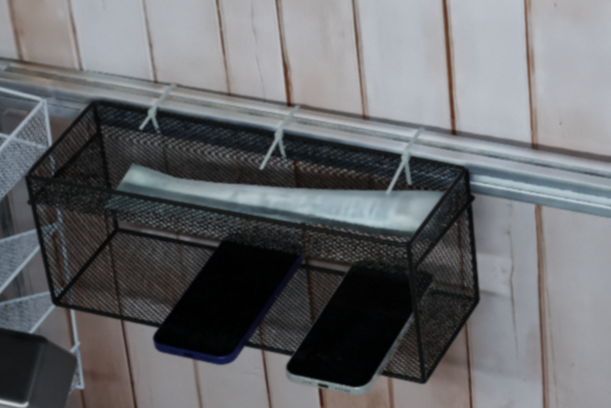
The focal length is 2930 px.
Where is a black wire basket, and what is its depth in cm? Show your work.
Position in the image: (69, 182)
Edge pixels: (28, 195), (478, 281)
Size in the image = sqrt((478 - 28)**2 + (281 - 195)**2) = 458 px
Real size ~ 35.9 cm
Distance from the camera = focal length * real size / size in the image = 2930 * 35.9 / 458 = 229.7 cm
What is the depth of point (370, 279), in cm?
231.0
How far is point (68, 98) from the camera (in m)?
2.377
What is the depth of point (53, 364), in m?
1.211
